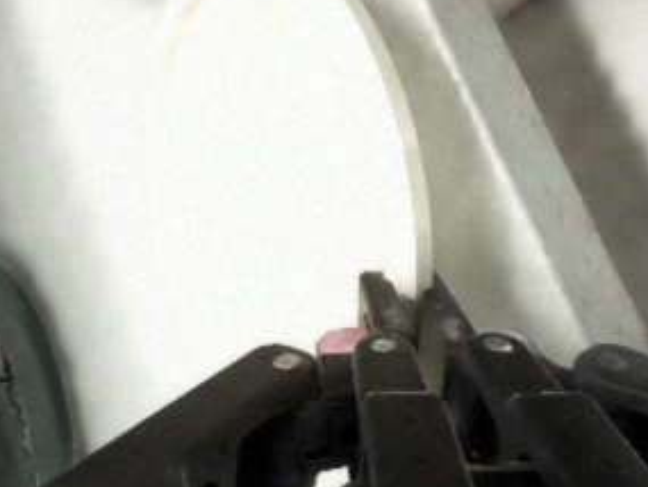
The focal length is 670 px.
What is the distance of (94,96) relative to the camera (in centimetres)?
34.4

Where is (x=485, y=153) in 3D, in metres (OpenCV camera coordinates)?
(0.042, -0.024, 0.182)

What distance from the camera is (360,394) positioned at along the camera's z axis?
0.361ft

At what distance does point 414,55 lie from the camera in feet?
0.630

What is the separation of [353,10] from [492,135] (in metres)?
0.051

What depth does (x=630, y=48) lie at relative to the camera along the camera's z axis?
30.6 centimetres

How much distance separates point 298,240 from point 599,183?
174 mm

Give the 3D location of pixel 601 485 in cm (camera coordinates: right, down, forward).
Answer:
(3.3, 3.0, 8.4)

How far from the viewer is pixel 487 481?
94mm

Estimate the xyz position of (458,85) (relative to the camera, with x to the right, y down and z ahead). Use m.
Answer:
(0.035, -0.042, 0.184)

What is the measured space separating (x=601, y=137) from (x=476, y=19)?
151 millimetres

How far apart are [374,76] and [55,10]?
0.901 ft

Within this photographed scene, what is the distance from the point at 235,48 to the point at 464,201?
0.101m

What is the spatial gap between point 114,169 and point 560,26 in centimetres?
23.0

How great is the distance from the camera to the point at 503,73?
196 millimetres

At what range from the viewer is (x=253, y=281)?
259 mm

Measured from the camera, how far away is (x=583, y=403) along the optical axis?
0.100 metres

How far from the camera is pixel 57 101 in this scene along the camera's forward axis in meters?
0.380
